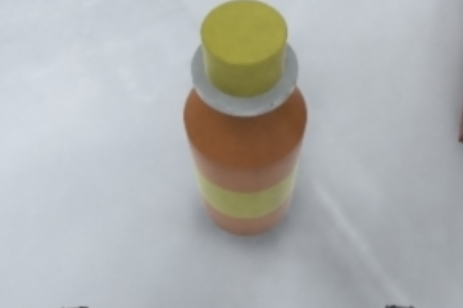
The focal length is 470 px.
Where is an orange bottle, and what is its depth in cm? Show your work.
Pixel: (259, 118)
Edge pixels: (185, 107), (305, 127)
Apparent span = √((305 - 185)² + (127 - 107)²) = 122 px
Physical span ≈ 3.9 cm
Depth = focal length · physical span / apparent span = 470 · 3.9 / 122 = 15.0 cm
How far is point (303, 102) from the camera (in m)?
0.152
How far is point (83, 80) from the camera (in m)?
0.248
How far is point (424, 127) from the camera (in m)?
0.232
